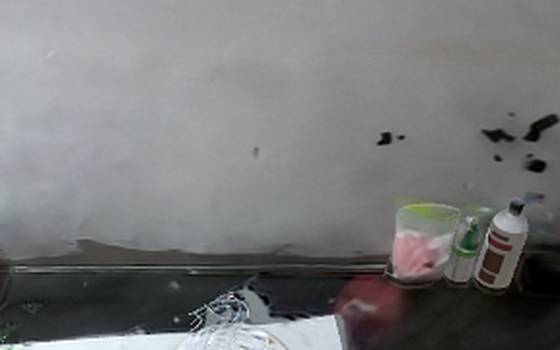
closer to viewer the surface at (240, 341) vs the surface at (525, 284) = surface at (240, 341)
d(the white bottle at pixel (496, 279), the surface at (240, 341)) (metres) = 0.65
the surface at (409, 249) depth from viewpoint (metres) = 1.60
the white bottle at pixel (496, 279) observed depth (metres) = 1.64
